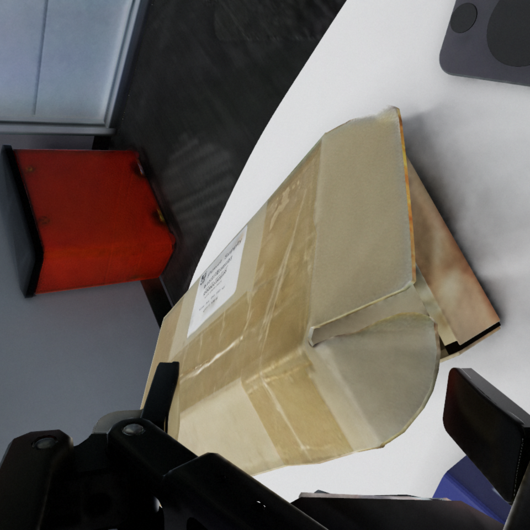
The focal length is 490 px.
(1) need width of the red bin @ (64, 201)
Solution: Roughly 26.4 inches.
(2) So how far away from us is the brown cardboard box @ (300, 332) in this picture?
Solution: About 7.4 inches from the camera.
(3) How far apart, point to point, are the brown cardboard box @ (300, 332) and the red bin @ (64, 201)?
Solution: The distance is about 77.2 inches.
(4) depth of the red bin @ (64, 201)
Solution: About 80.2 inches.
